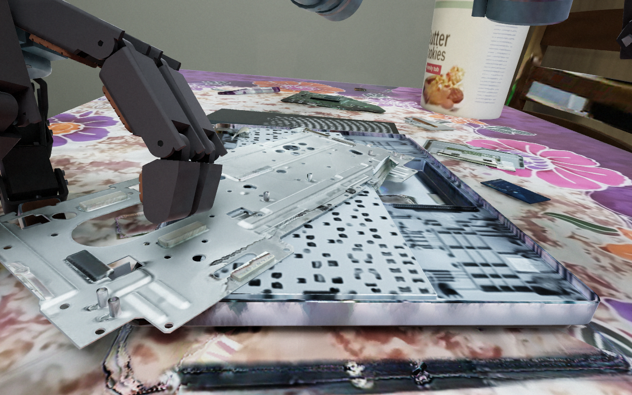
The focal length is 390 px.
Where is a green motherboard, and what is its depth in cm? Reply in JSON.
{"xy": [295, 98], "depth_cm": 71.8}
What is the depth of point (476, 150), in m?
0.501
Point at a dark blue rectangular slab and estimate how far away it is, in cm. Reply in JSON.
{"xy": [517, 193], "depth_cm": 36.7}
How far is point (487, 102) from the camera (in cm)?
70.1
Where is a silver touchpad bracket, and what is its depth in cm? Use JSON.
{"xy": [465, 149], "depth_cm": 50.1}
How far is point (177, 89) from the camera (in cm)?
17.9
